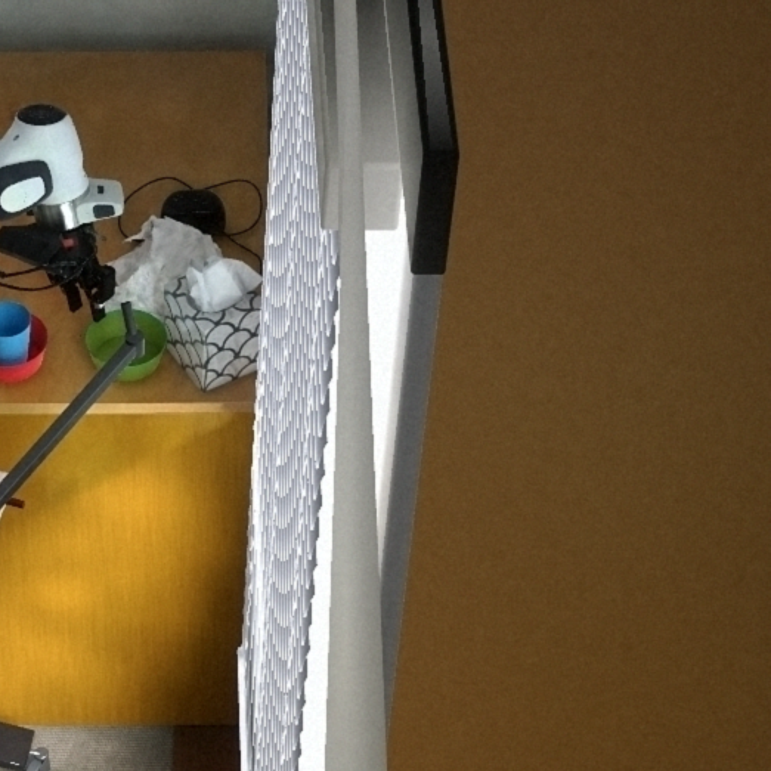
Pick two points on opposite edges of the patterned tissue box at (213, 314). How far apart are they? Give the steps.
Physical size ≈ 20.2 cm
Edge pixels: (213, 255), (213, 389)
Size in pixels = 389 - 255 = 134 px
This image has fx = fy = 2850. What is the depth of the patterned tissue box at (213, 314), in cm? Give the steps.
Distance from the camera = focal length · physical size / size in pixels = 2850 · 20.2 / 134 = 429.6 cm
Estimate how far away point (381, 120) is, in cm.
240.5
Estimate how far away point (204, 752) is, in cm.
467.5
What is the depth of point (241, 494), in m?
4.316
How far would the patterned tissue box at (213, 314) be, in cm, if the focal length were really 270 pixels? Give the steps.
Distance from the camera = focal length · physical size / size in pixels = 270 · 20.2 / 134 = 40.7 cm
